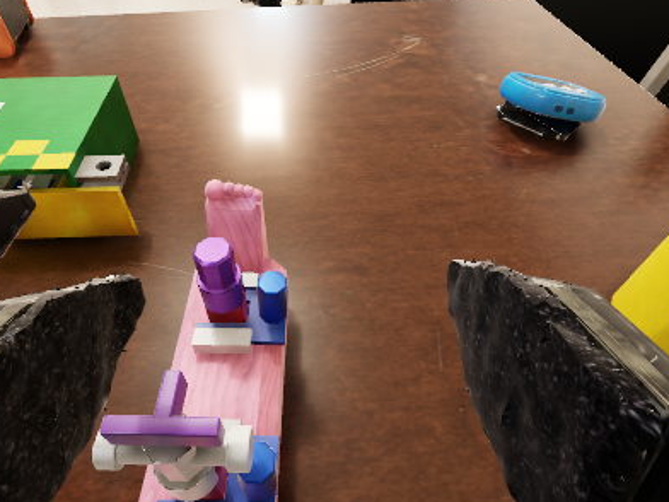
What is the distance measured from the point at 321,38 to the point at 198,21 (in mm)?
157

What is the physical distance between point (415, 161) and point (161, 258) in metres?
0.20

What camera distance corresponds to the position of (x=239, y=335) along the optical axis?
0.577ft

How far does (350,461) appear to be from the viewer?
0.19 metres

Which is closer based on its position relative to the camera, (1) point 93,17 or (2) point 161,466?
(2) point 161,466

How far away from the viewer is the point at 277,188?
1.018ft

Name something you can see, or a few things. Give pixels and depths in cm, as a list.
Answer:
- tap [190, 451]: 10.9 cm
- blue forked slider [244, 497]: 14.0 cm
- purple stepped cylinder [224, 274]: 15.9 cm

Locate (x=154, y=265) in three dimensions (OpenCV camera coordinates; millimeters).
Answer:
(-113, 9, 258)

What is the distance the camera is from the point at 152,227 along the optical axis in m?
0.28

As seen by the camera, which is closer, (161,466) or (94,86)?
(161,466)

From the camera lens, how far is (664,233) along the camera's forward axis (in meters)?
0.30

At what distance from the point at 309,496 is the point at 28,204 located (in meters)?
0.16

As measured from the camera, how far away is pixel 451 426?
204mm

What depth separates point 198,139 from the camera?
34.7cm

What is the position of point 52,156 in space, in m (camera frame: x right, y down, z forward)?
(-0.164, -0.055, 0.236)

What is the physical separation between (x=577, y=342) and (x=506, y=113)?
0.36 metres

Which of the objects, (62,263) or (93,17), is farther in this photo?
(93,17)

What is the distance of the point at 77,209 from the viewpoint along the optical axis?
24.7 centimetres
